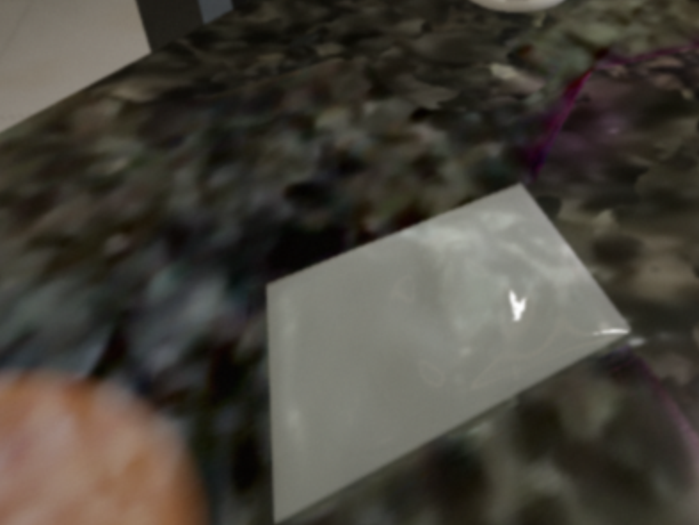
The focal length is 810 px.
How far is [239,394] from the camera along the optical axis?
5.55 inches

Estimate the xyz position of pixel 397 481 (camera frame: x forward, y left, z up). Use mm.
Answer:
(126, -8, -33)

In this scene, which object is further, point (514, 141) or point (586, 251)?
point (514, 141)

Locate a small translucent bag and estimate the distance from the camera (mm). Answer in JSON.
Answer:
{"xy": [504, 312], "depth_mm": 141}

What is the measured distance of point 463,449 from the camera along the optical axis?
128 mm

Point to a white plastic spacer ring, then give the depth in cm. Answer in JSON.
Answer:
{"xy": [506, 2], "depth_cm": 22.3}

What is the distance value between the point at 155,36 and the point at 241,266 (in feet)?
2.32

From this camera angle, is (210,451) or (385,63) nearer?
(210,451)

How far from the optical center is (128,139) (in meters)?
0.20

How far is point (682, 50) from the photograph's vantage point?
204 millimetres

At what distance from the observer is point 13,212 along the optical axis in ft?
0.60

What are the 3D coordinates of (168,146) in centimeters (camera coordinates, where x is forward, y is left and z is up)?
(19.4, 4.1, 2.7)

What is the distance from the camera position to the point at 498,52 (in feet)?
0.69

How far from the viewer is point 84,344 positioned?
15.3 centimetres

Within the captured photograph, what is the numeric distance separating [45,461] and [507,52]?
145 mm

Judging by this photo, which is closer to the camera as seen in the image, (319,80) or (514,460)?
(514,460)

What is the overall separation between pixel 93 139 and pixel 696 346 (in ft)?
0.47

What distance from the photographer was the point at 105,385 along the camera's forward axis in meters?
0.15
